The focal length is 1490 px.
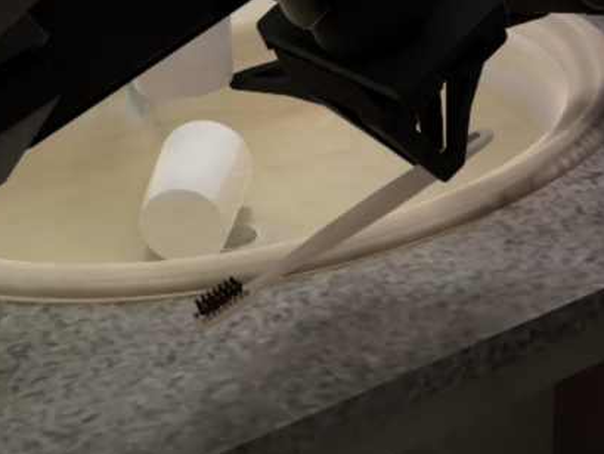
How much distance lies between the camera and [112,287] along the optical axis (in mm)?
754

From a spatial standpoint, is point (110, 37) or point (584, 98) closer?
point (110, 37)

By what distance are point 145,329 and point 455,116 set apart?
183 millimetres

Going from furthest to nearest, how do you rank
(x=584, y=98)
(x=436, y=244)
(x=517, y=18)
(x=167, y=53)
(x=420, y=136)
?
(x=584, y=98), (x=517, y=18), (x=436, y=244), (x=420, y=136), (x=167, y=53)

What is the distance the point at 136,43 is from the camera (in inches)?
20.13

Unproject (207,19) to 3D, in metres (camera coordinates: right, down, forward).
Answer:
(-0.034, -0.075, 0.542)

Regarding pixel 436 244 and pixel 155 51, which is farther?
pixel 436 244

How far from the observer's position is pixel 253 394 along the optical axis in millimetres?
671

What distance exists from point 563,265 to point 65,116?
1.111 ft

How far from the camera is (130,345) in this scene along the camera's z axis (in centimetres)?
71.4

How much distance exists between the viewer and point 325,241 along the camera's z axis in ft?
2.21

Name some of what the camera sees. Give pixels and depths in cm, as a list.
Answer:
- white toothbrush (397, 191): 69.4 cm
- white cup (195, 151): 98.3 cm

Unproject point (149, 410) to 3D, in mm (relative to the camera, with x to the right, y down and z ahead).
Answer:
(-68, 82, 664)

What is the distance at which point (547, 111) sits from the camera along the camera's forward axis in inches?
39.83

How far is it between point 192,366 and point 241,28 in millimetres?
465

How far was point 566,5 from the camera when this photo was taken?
2.809 feet

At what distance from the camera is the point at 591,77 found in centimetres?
96.5

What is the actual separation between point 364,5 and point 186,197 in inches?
14.11
